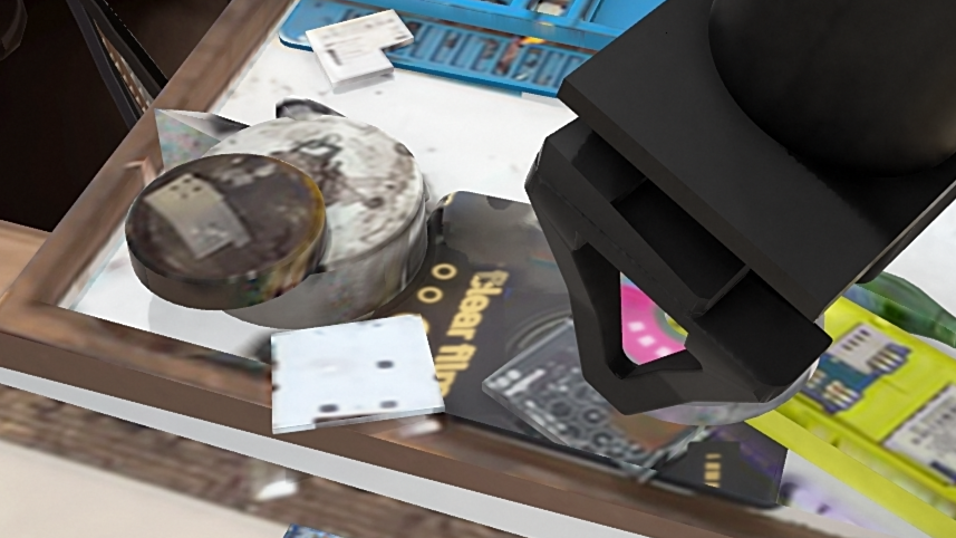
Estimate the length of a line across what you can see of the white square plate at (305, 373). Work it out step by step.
Physical size ≈ 4.3 cm
Opposite edges: (272, 383), (432, 362)
Size in pixels = √((432 − 272)² + (383 − 362)²) = 161 px
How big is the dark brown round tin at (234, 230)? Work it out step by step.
Physical size ≈ 5.2 cm
Opposite edges: (128, 248), (325, 215)
Size in pixels = √((325 − 128)² + (248 − 215)²) = 200 px
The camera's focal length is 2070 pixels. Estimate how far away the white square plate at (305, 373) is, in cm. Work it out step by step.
Depth = focal length × physical size / size in pixels = 2070 × 4.3 / 161 = 55.3 cm
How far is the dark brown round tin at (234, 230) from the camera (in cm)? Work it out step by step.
Depth = focal length × physical size / size in pixels = 2070 × 5.2 / 200 = 53.8 cm
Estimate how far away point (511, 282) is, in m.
0.56
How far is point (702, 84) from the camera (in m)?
0.40
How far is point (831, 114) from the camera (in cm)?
38.2
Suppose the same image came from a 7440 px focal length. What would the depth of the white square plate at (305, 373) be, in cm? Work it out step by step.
Depth = focal length × physical size / size in pixels = 7440 × 4.3 / 161 = 198.7 cm
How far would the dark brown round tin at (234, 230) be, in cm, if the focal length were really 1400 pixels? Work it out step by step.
Depth = focal length × physical size / size in pixels = 1400 × 5.2 / 200 = 36.4 cm
